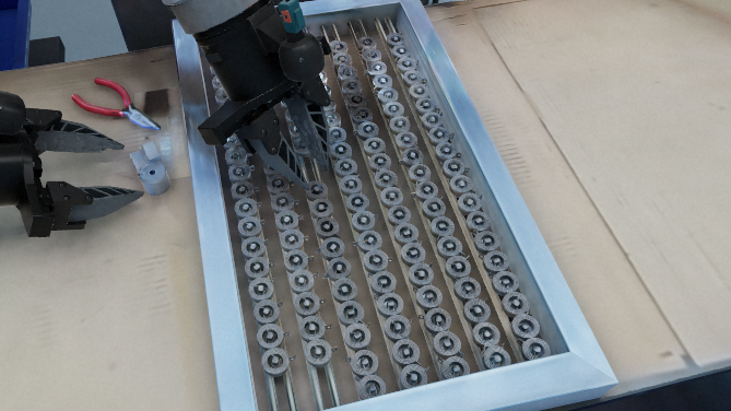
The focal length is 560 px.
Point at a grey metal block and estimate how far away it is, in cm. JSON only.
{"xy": [155, 184], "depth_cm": 54.5}
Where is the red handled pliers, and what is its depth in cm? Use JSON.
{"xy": [139, 117], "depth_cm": 60.8}
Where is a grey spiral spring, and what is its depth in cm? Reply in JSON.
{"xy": [478, 335], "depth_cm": 45.4}
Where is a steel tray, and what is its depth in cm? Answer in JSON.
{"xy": [558, 318], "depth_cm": 45.0}
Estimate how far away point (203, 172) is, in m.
0.531
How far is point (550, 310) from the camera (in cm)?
45.5
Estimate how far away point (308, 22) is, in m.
0.670
